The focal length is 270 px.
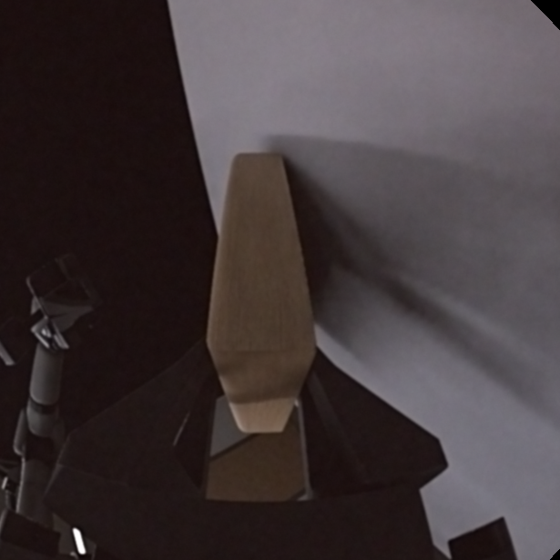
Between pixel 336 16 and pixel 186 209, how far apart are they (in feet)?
3.327

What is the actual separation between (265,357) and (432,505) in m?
0.219

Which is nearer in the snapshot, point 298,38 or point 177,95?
point 298,38

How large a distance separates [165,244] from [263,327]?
1.037 metres

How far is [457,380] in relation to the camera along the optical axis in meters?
0.101

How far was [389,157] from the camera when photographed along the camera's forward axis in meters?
0.091

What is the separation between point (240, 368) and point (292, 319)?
0.020m

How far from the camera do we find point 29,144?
50.3 cm

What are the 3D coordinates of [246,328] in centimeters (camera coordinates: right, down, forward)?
(-0.8, 1.2, 6.8)

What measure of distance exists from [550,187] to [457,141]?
0.107ft

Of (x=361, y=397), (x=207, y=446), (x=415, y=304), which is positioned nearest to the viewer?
(x=361, y=397)

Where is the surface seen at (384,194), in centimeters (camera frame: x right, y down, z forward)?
(4.3, -3.5, 10.1)

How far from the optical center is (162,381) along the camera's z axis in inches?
2.54

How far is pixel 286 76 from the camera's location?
110 mm

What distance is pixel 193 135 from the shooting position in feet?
2.864

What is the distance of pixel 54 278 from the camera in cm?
24.8

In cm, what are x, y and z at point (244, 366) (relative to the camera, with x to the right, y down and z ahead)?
(-0.9, 2.3, 7.0)

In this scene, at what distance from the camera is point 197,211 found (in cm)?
102.8

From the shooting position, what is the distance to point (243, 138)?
0.558ft

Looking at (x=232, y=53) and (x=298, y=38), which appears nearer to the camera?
(x=298, y=38)

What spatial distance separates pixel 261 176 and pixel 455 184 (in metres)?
0.084

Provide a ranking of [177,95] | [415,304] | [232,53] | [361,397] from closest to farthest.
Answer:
[361,397] < [415,304] < [232,53] < [177,95]

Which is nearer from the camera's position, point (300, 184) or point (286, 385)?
point (286, 385)
